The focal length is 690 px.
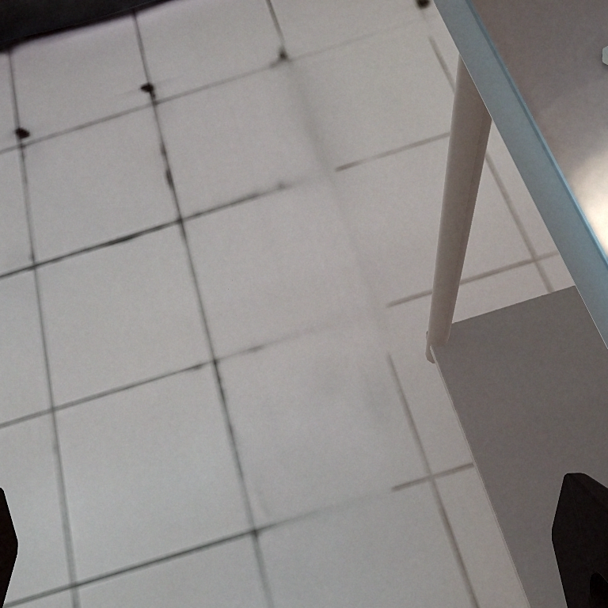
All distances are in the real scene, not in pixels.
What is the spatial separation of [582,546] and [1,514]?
8.9 centimetres

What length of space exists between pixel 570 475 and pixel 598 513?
0.035 ft

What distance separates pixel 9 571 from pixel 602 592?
9.1 centimetres

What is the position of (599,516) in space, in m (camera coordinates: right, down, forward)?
(0.040, 0.029, 0.094)

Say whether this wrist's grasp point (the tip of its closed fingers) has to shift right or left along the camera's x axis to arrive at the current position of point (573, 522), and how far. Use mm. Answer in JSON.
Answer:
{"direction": "right", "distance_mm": 44}

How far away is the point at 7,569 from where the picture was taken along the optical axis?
11.0 centimetres

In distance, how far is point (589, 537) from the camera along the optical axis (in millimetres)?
97

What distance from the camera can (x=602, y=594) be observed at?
0.319ft

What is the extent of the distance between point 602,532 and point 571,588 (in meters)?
0.017

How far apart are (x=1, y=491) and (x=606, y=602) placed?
0.092 meters

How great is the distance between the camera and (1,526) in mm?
108

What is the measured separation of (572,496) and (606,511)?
1.2 centimetres

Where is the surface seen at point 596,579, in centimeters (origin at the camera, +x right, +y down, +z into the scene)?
(4.1, 3.9, 9.7)

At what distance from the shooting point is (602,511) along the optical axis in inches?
3.66

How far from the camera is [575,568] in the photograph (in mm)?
102

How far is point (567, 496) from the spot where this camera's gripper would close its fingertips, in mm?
45

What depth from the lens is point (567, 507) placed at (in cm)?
10.6

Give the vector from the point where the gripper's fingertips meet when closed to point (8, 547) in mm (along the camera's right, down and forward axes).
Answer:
(-44, 6, -1)

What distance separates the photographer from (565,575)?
10.6 centimetres

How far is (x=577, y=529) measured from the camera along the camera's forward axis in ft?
0.334

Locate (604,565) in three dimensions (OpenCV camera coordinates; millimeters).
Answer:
(40, 35, 92)
